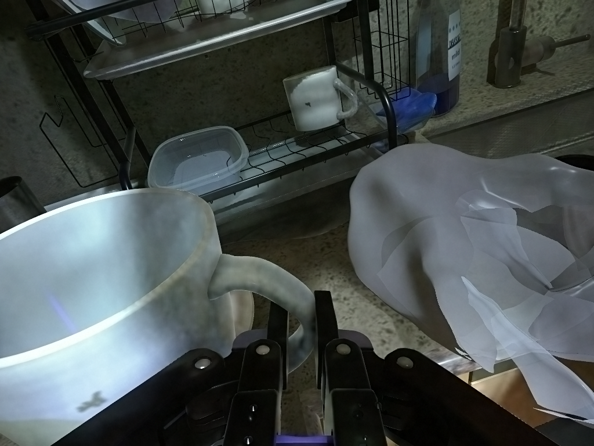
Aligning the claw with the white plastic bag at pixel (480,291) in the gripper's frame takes 20.2 centimetres to the right and 11.1 centimetres down.
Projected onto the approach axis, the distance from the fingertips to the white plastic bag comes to 21.7 centimetres.
